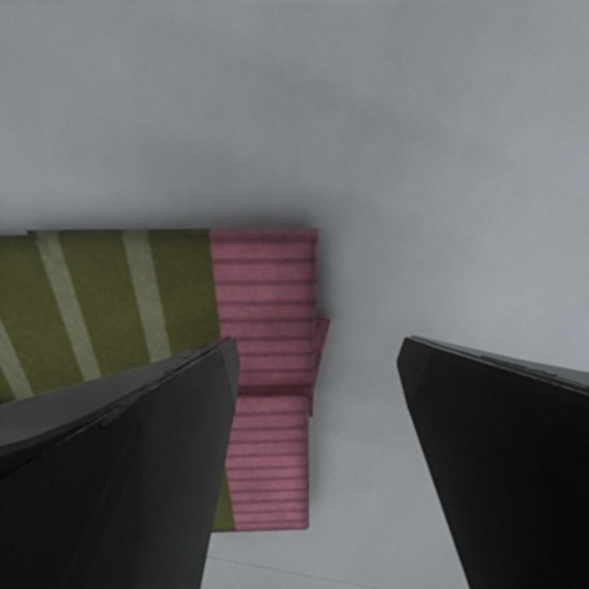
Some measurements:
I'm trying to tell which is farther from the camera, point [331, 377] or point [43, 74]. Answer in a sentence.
Comparing point [331, 377] with point [43, 74], the object at greater depth is point [331, 377].

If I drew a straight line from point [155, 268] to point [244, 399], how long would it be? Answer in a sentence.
The straight-line distance between point [155, 268] and point [244, 399] is 0.054 metres.

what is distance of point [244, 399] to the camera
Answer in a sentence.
Measured from the camera, point [244, 399] is 0.120 metres away.

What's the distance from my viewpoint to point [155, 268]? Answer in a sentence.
The distance from the camera to point [155, 268] is 0.105 metres.

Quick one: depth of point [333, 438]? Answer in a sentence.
Point [333, 438] sits 0.152 metres from the camera.

